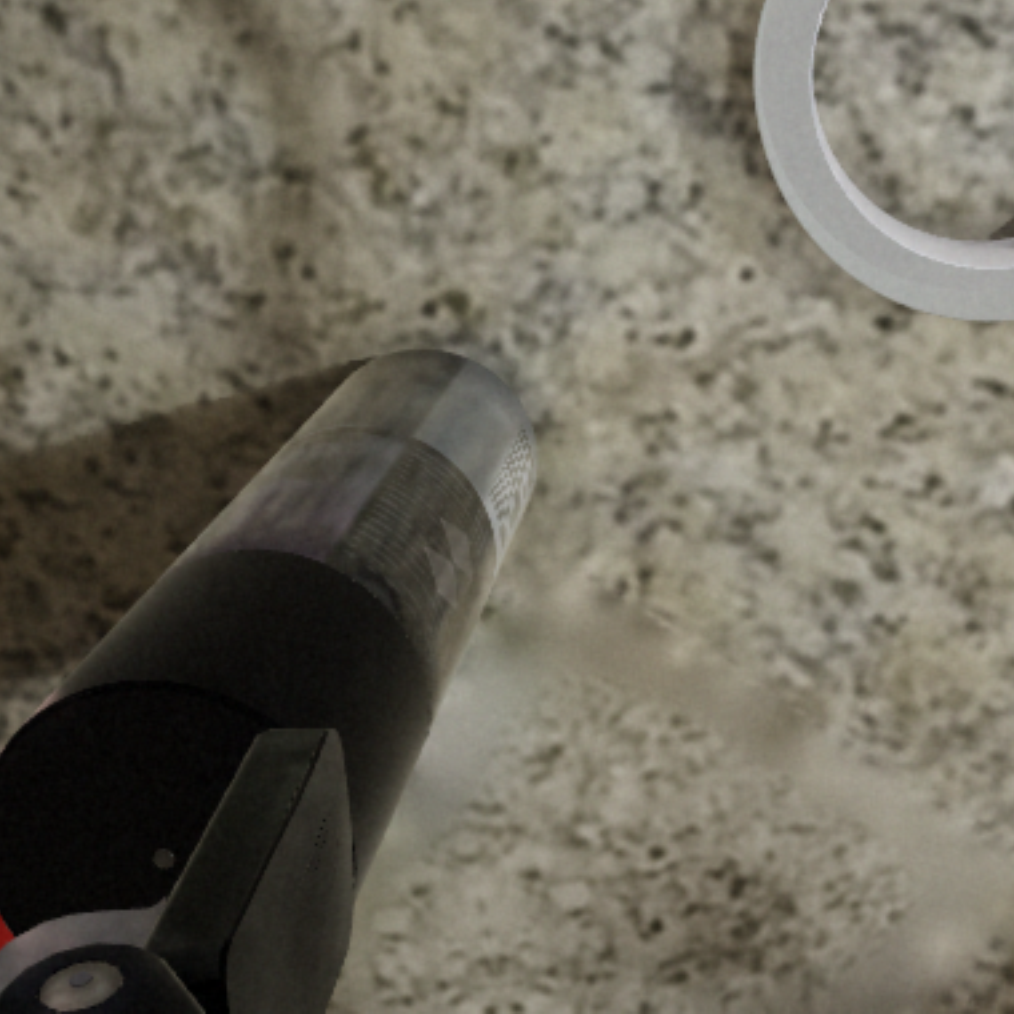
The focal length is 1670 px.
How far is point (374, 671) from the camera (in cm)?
24.6
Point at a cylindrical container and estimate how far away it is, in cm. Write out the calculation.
Pixel: (454, 494)
Opposite edges: (279, 451), (496, 577)
Size in pixels = sqrt((496 - 279)^2 + (577 - 451)^2) = 251 px
Real size: about 4.7 cm
Depth = focal length * real size / size in pixels = 1670 * 4.7 / 251 = 31.3 cm
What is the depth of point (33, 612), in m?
0.405
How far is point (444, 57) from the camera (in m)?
0.365
